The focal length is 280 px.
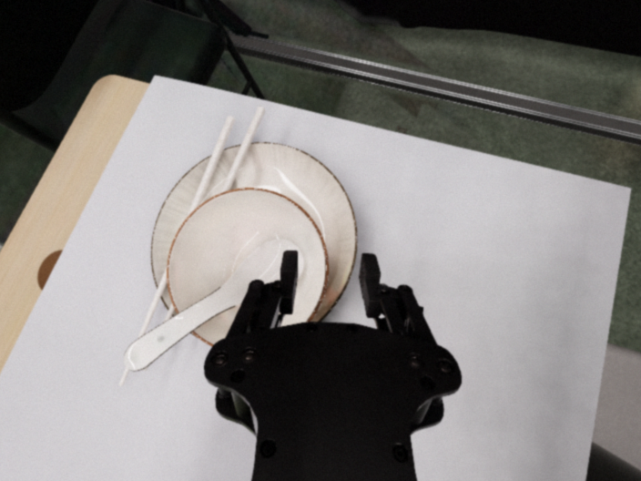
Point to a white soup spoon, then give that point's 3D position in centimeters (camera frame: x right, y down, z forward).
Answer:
(140, 354), at (-11.0, 6.9, 17.5)

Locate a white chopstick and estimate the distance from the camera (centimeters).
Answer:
[227,133], 25.8 centimeters

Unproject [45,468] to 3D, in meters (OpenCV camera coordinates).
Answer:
(-0.243, 0.201, 0.256)

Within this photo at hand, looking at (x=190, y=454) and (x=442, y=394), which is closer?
(x=442, y=394)

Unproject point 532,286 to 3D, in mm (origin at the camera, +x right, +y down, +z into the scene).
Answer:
(177, 38, 240)

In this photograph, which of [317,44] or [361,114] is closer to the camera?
[361,114]

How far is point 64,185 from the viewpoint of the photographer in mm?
339

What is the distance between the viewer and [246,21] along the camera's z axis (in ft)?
3.676

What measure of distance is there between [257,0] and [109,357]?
1.389 metres

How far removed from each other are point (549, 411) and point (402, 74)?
1.018 meters

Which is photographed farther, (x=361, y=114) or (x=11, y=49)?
(x=361, y=114)

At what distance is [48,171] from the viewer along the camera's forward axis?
1.135ft

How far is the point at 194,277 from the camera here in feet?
0.737

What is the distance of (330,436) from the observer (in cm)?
8.3

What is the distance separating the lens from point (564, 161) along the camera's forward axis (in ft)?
2.846

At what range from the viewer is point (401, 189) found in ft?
0.884

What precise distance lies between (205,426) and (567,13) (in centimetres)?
123.9

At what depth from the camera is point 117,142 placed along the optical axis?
343mm

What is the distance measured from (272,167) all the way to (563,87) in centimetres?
112.7
